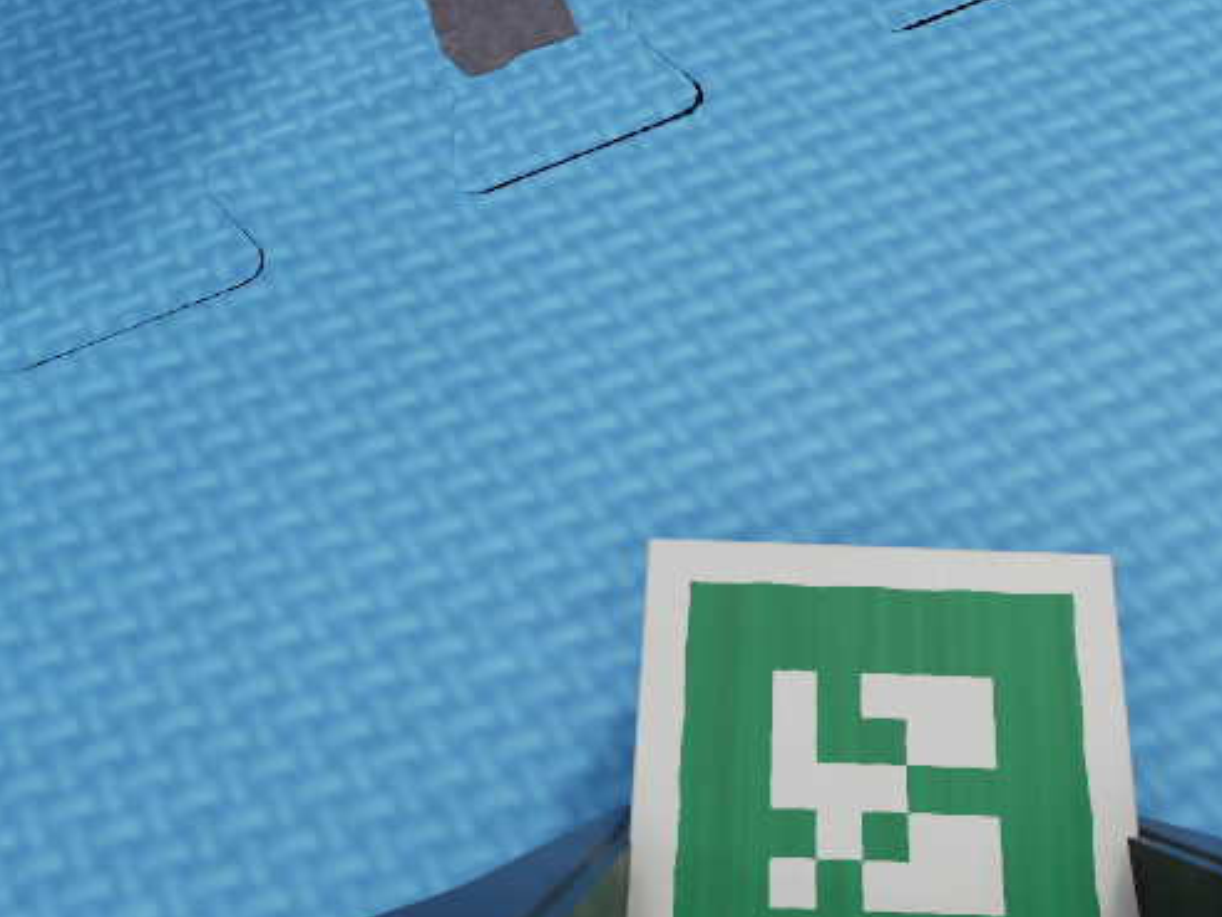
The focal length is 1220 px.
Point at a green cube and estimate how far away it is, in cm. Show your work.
Position in the image: (875, 888)
Edges: (630, 802), (1137, 820)
Span in pixels = sqrt((1137 - 630)**2 + (820 - 802)**2) = 507 px
Actual span ~ 3.3 cm
Depth = focal length * actual span / span in pixels = 1220 * 3.3 / 507 = 7.9 cm
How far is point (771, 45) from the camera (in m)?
0.16
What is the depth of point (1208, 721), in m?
0.12
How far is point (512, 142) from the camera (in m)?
0.15
